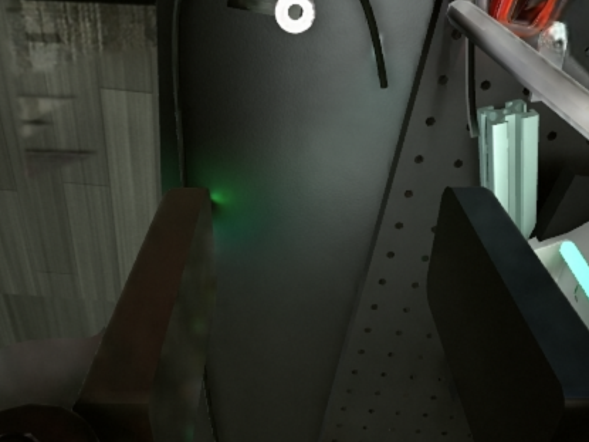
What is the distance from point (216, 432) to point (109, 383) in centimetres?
48.2

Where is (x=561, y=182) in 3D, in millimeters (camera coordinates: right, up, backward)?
(154, 22, -280)

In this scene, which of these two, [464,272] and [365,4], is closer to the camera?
[464,272]

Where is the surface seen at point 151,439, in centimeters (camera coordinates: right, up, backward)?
(-1.2, -1.8, -4.1)

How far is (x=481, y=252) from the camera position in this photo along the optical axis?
0.057m

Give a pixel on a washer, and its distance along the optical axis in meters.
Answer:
[300,23], 0.265 meters

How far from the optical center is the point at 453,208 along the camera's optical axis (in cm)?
6.7

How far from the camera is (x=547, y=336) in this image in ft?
0.146

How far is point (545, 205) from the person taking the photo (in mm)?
292

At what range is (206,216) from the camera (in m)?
0.068

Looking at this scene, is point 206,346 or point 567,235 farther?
point 567,235

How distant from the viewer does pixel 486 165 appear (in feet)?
0.967

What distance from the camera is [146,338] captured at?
0.044m

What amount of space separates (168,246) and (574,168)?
11.14 inches

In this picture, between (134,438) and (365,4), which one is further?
(365,4)

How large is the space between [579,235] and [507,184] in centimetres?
5.2

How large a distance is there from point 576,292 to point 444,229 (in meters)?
0.260

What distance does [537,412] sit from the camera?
0.044 m
